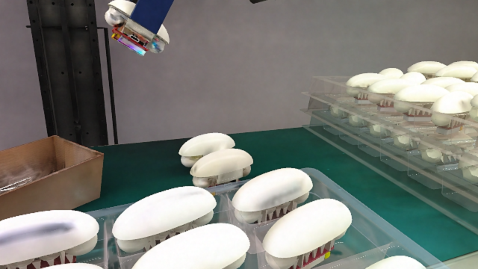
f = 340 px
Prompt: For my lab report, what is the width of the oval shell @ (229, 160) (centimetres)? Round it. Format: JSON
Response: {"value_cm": 3}

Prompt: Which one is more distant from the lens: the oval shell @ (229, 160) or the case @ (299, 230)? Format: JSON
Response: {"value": "oval shell"}

